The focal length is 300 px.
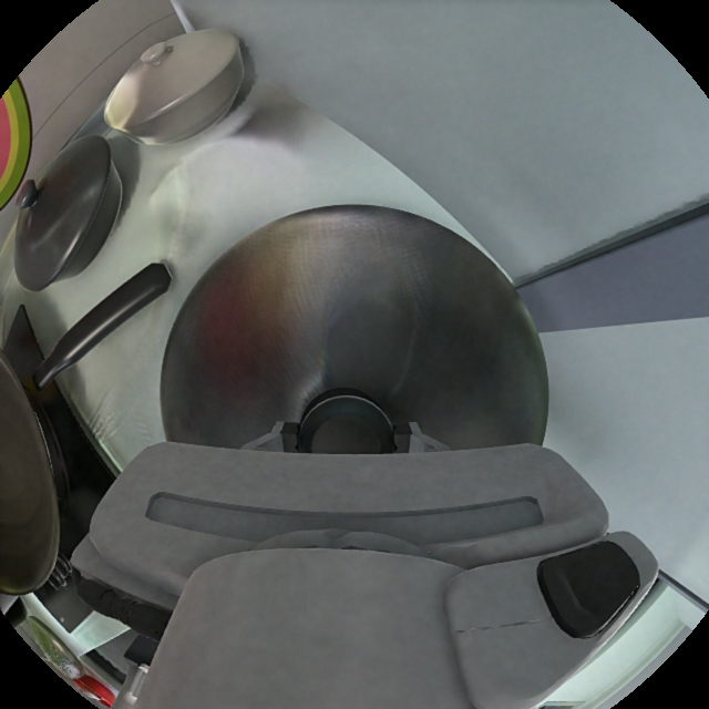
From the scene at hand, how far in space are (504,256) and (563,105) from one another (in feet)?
0.556

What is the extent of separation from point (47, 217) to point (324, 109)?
0.338 meters

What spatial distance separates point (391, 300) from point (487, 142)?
0.135m

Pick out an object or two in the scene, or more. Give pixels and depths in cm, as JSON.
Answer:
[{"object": "light grey casserole", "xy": [158, 104], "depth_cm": 18.2}, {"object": "small lidded pan", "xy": [59, 249], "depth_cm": 19.9}]

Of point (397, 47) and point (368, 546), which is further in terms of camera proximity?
point (397, 47)

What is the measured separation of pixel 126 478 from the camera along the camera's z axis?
93 millimetres

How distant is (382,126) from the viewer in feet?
0.732

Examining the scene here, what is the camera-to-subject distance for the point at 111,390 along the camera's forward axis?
0.883 feet

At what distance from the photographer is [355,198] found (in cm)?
26.9

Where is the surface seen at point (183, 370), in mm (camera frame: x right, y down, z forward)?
(-138, 13, 216)

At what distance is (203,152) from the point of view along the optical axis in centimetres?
26.8

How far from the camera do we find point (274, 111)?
0.268 metres

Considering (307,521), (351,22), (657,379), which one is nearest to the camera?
(307,521)

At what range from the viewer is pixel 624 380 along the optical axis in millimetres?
207

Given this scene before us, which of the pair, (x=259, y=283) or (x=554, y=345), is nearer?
(x=259, y=283)

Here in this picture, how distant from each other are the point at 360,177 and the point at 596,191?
22.0 cm

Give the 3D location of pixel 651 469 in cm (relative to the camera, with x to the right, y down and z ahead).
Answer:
(38.0, 14.6, 22.9)

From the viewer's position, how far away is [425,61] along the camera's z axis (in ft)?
0.412
